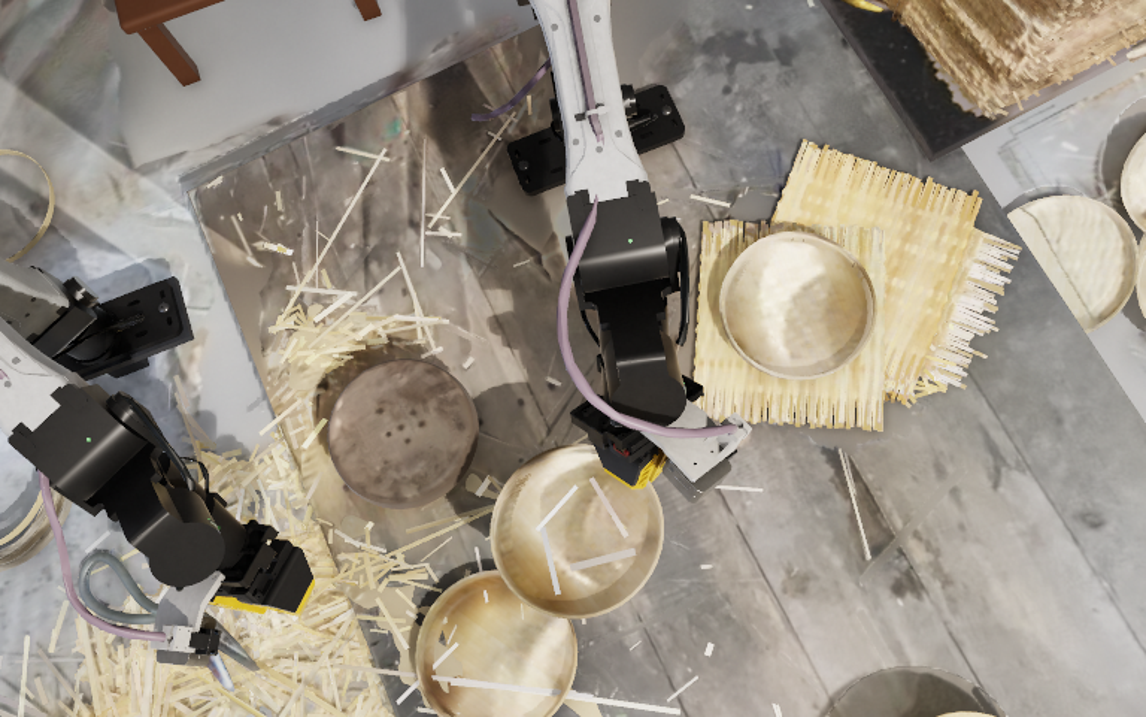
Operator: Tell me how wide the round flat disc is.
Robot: 15.5 cm
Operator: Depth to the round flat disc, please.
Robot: 109.8 cm
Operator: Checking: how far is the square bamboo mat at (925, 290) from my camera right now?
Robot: 114.9 cm
